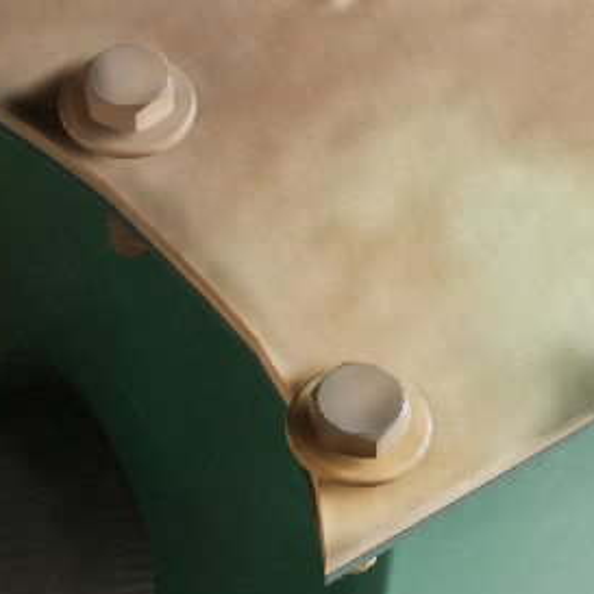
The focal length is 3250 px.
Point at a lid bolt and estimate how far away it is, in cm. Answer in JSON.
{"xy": [368, 407], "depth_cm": 52.4}
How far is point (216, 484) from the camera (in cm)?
67.9
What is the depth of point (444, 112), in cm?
57.3
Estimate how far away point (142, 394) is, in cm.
69.4
